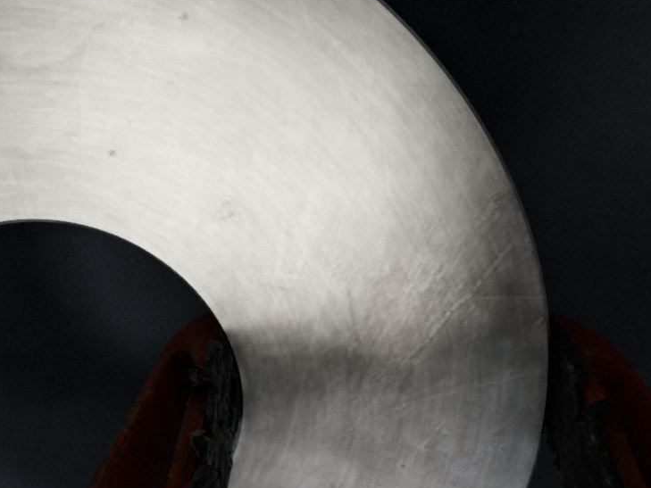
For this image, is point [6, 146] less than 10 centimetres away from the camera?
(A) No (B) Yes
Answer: B
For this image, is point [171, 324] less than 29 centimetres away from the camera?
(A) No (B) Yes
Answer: B
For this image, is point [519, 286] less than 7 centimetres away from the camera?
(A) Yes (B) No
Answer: B
